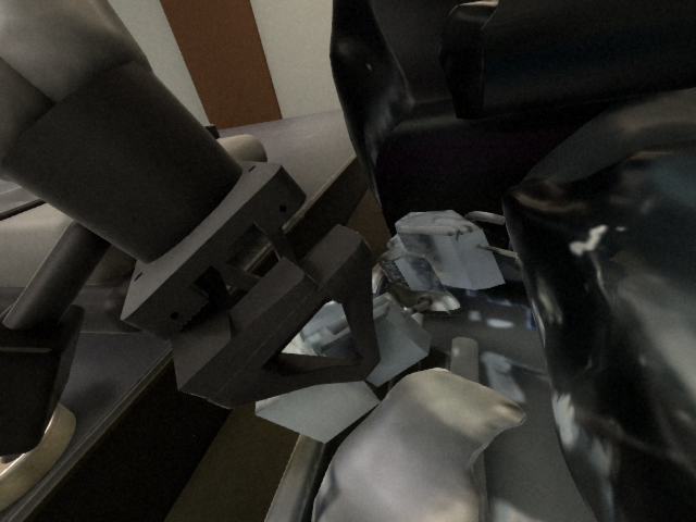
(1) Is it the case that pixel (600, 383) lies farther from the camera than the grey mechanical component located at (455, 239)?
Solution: No
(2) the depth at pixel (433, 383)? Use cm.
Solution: 14.1 cm
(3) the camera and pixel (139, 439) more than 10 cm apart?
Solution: Yes
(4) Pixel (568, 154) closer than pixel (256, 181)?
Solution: No
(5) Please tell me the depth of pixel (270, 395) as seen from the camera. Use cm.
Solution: 9.5 cm
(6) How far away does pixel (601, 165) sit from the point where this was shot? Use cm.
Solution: 16.1 cm
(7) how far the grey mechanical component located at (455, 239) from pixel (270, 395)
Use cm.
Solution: 16.2 cm
